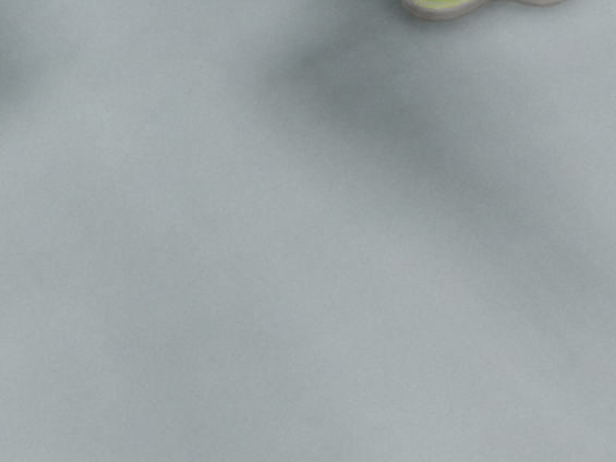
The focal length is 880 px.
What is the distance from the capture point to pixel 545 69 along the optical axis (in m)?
0.173

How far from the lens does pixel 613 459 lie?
0.405 ft

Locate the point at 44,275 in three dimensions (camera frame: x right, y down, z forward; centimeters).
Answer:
(-4.7, 0.8, 15.9)

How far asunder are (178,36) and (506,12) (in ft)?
0.234

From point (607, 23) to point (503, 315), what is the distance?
75mm

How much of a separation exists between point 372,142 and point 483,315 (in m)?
0.044

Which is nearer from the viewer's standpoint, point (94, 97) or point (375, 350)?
point (375, 350)

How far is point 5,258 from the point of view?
163 mm

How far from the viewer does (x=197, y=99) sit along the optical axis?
0.597ft

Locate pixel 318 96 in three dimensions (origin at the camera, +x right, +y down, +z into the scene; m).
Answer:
(0.002, -0.027, 0.177)

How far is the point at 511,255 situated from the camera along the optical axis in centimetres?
14.7

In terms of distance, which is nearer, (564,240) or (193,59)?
(564,240)

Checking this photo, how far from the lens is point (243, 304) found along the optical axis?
5.87 inches

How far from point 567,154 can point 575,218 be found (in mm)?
15

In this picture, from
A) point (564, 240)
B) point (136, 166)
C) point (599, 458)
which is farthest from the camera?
point (136, 166)

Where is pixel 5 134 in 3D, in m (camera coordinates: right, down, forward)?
(-0.061, -0.020, 0.183)

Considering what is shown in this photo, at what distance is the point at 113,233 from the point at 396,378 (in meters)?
0.060

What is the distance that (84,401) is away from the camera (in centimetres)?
14.2

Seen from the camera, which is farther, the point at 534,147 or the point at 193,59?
the point at 193,59

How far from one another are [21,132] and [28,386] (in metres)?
0.060

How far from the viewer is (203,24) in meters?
0.197

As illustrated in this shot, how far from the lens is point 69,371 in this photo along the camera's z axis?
14.6 centimetres

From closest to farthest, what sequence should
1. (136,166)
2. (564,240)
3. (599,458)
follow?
(599,458), (564,240), (136,166)
